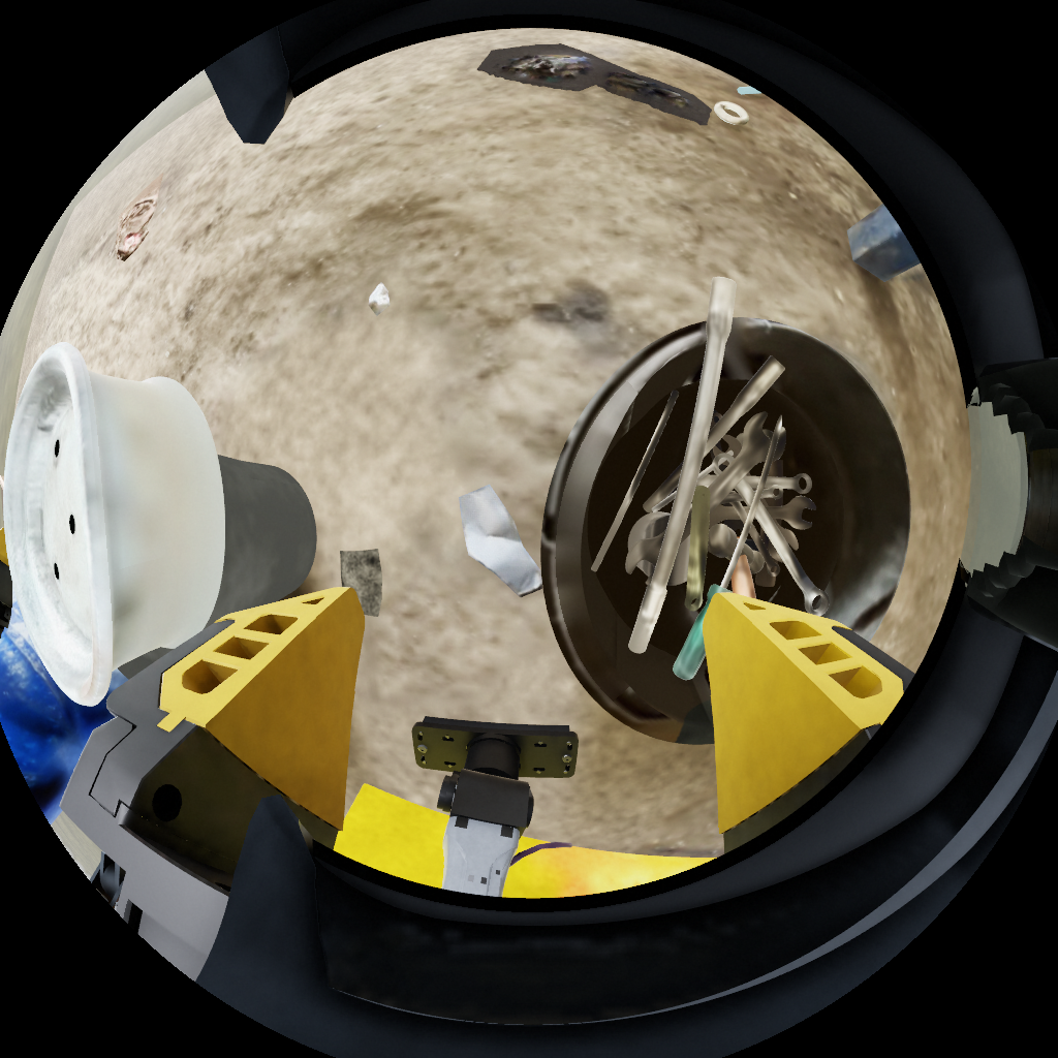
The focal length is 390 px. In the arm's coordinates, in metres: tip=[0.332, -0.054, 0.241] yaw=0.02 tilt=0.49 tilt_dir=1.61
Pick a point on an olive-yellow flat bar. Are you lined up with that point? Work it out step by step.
Olive-yellow flat bar: at (694, 568)
Going straight down, the gripper lands at: (535, 514)
Offset right in the image ≈ 0.140 m
Offset up in the image ≈ -0.037 m
Image right, in the arm's axes = (cos(yaw), sin(yaw)) = (cos(0.02), sin(0.02)) = (1.000, 0.020)
Image up, in the arm's axes = (-sin(yaw), cos(yaw)) = (-0.020, 1.000)
Move = offset right × image right + offset up × image up = 0.140 × (1.000, 0.020) + (-0.037) × (-0.020, 1.000) = (0.141, -0.034) m
Goal = tip + move = (0.332, -0.054) + (0.141, -0.034) = (0.473, -0.088) m
Length of the move = √(0.141² + (-0.034)²) = 0.145 m
Lined up (within 0.02 m)? 0.145 ≥ 0.02, so no
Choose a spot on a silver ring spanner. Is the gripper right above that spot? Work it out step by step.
Silver ring spanner: at (788, 558)
Going straight down, the gripper lands at: (535, 514)
Offset right in the image ≈ 0.242 m
Offset up in the image ≈ -0.028 m
Image right, in the arm's axes = (cos(yaw), sin(yaw)) = (cos(0.02), sin(0.02)) = (1.000, 0.020)
Image up, in the arm's axes = (-sin(yaw), cos(yaw)) = (-0.020, 1.000)
Move = offset right × image right + offset up × image up = 0.242 × (1.000, 0.020) + (-0.028) × (-0.020, 1.000) = (0.243, -0.023) m
Goal = tip + move = (0.332, -0.054) + (0.243, -0.023) = (0.575, -0.077) m
Length of the move = √(0.243² + (-0.023)²) = 0.244 m
Lined up (within 0.02 m)? 0.244 ≥ 0.02, so no
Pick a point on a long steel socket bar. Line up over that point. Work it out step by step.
Long steel socket bar: at (721, 319)
Going straight down, the gripper lands at: (535, 514)
Offset right in the image ≈ 0.120 m
Offset up in the image ≈ 0.146 m
Image right, in the arm's axes = (cos(yaw), sin(yaw)) = (cos(0.02), sin(0.02)) = (1.000, 0.020)
Image up, in the arm's axes = (-sin(yaw), cos(yaw)) = (-0.020, 1.000)
Move = offset right × image right + offset up × image up = 0.120 × (1.000, 0.020) + 0.146 × (-0.020, 1.000) = (0.117, 0.148) m
Goal = tip + move = (0.332, -0.054) + (0.117, 0.148) = (0.449, 0.094) m
Length of the move = √(0.117² + 0.148²) = 0.189 m
Lined up to begin with (within 0.02 m)? 0.189 ≥ 0.02, so no
